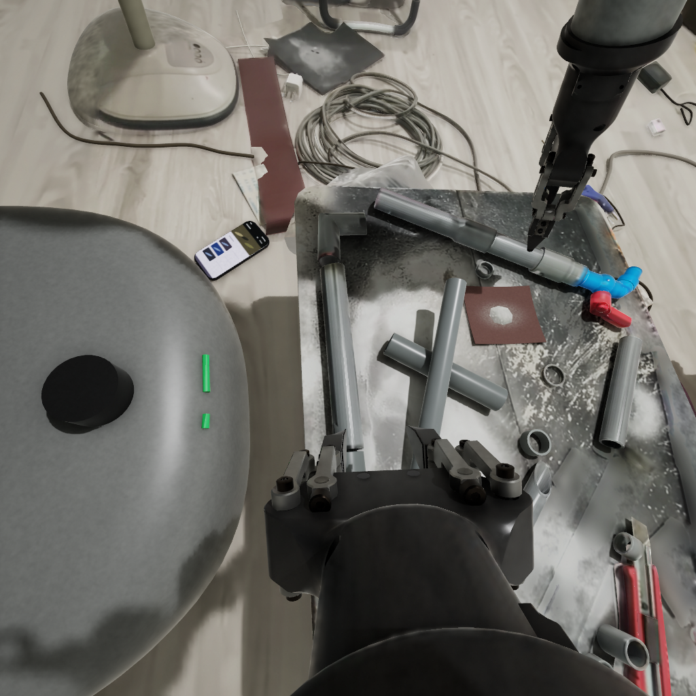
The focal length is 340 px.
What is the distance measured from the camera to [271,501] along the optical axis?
12.1 cm

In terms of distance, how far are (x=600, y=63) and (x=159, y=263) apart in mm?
434

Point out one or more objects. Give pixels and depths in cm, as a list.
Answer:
- thick grey pipe (329,282): 36.9 cm
- grey elbow fitting (334,227): 39.9 cm
- long brown sandpaper strip (268,119): 85.3 cm
- dark grey sheet (344,57): 97.2 cm

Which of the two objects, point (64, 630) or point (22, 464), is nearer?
point (64, 630)

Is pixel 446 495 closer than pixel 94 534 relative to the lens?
Yes

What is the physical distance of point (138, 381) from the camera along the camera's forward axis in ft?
1.08

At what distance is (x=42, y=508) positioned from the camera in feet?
0.92

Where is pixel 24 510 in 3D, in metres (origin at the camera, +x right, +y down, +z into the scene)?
(-0.268, 0.135, 0.278)

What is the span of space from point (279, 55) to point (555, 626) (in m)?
1.25

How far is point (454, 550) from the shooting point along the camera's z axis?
0.241 feet

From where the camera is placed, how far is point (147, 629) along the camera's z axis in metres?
0.29

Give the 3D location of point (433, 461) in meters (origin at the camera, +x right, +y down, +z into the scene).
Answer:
(0.042, 0.056, 0.164)

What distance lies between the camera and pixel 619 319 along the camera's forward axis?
1.378 ft

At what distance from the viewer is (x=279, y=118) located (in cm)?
86.0

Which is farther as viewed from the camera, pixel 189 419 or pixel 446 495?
pixel 189 419

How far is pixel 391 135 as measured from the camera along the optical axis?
0.84 meters

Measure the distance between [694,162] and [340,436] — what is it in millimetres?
1458

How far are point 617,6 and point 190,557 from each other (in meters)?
0.53
